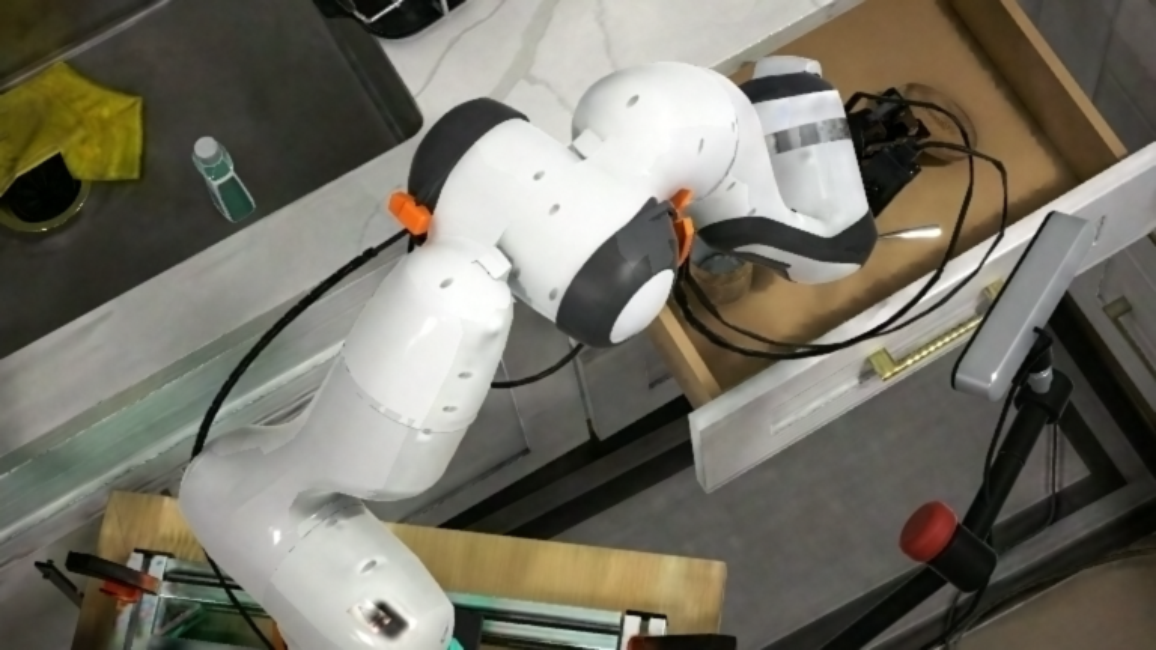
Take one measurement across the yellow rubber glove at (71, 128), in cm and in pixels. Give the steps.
True size ≈ 12.1 cm
Endpoints: (71, 66), (71, 176)
Size in pixels = 176 - 66 = 110 px
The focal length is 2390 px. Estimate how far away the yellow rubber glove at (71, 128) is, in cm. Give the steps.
Distance = focal length * true size / size in pixels = 2390 * 12.1 / 110 = 262.9 cm
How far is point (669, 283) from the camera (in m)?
1.727
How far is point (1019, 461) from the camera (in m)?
1.825
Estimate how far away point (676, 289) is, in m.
1.902
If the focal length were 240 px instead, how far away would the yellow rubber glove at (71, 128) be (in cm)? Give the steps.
Distance = focal length * true size / size in pixels = 240 * 12.1 / 110 = 26.4 cm
